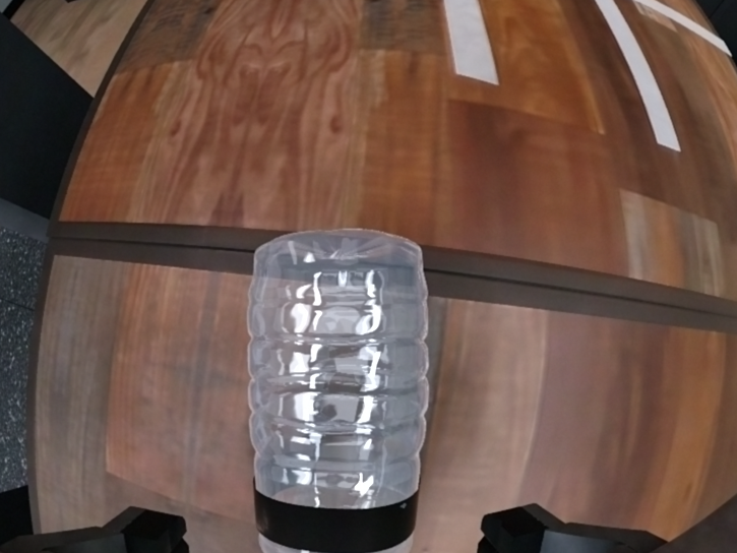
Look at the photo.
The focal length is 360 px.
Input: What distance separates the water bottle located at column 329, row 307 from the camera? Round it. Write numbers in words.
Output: four inches
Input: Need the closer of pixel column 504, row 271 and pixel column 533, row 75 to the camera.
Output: pixel column 504, row 271
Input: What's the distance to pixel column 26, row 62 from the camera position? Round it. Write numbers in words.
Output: seven inches
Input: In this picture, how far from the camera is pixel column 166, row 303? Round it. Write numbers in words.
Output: six inches
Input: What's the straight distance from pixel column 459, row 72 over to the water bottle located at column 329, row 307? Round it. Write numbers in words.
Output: six inches
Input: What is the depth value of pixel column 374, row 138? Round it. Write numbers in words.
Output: seven inches
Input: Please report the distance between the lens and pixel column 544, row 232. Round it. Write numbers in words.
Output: six inches
